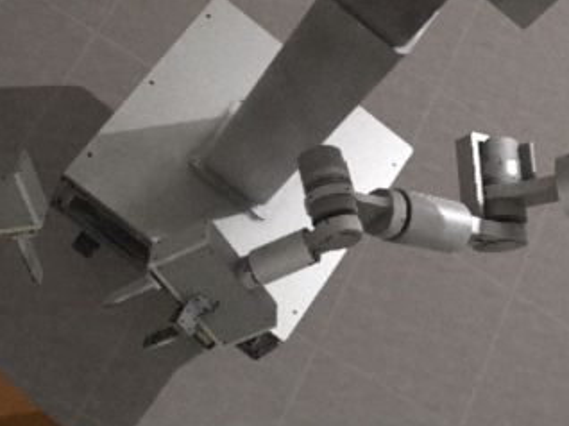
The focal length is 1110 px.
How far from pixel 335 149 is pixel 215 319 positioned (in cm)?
25.9

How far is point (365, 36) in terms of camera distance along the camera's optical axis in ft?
5.233

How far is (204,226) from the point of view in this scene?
1.321 m

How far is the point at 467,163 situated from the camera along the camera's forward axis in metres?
1.520

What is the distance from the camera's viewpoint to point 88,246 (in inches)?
91.16

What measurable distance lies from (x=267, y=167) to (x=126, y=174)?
0.272m

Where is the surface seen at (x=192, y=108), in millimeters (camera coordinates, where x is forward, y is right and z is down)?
(2169, -179, -203)

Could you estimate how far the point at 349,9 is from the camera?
1.580 meters

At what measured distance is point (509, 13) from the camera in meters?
1.401

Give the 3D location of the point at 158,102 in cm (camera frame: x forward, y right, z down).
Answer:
(214.7, -24.3, -21.1)

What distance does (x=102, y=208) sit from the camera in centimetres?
206.9

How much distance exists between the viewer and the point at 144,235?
2049mm

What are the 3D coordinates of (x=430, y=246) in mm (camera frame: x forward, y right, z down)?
(1422, 188, 43)

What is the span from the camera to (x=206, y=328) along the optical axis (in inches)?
54.67

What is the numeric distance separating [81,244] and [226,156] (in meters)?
0.444
